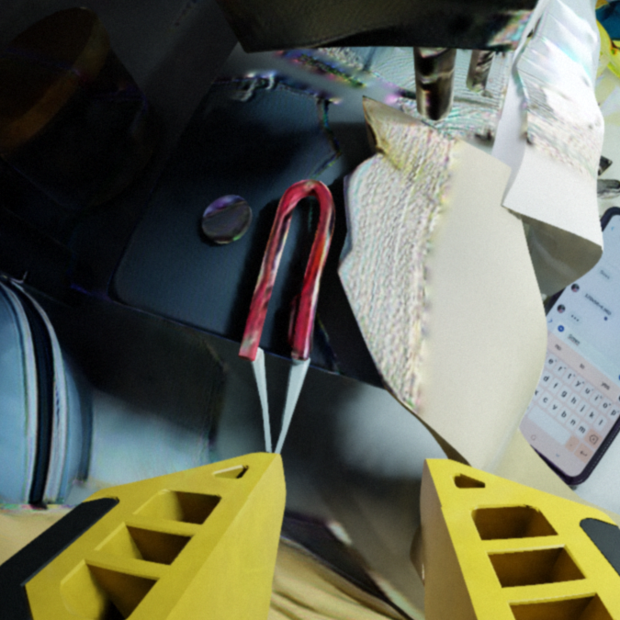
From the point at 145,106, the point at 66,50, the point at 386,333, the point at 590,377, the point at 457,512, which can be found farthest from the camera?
the point at 145,106

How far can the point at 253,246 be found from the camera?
183 millimetres

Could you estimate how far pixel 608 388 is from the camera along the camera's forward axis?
0.729 ft

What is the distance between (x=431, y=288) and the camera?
0.152m

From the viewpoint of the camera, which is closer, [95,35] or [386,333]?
[386,333]

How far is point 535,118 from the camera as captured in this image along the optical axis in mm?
163

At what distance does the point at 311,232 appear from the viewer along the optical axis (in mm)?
179

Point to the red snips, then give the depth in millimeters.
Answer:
[297,321], 159 millimeters

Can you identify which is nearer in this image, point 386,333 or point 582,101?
point 386,333

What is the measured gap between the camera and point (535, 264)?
0.717 ft

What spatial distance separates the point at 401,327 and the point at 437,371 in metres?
0.018

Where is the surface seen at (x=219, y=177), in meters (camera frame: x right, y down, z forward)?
(-0.039, -0.056, 0.197)

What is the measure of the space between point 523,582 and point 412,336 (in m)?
0.096

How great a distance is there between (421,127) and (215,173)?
8.8 centimetres

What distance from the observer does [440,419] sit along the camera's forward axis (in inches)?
5.36

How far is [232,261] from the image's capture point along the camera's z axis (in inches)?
7.20

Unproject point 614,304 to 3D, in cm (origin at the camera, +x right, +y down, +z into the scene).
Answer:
(17.3, -0.4, 23.5)

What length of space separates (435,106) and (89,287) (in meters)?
0.267
